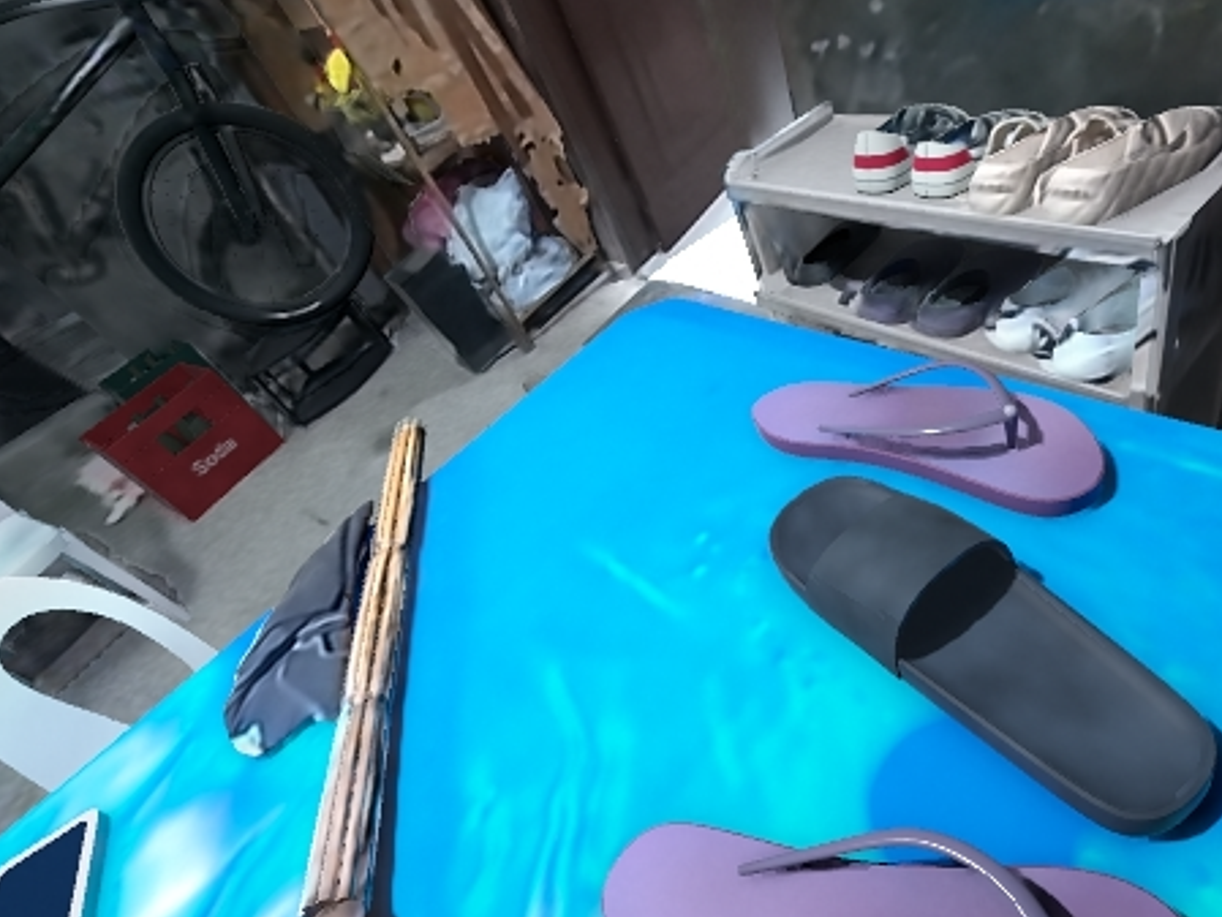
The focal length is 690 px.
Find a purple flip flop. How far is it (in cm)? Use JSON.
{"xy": [1041, 477], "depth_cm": 43.5}
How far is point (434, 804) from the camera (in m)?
0.438
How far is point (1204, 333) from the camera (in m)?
0.831
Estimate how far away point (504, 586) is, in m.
0.556
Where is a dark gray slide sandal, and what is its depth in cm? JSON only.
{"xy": [992, 668], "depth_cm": 36.4}
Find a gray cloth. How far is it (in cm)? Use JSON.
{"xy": [311, 687], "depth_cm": 52.6}
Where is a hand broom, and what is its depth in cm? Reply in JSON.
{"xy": [344, 834], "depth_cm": 41.1}
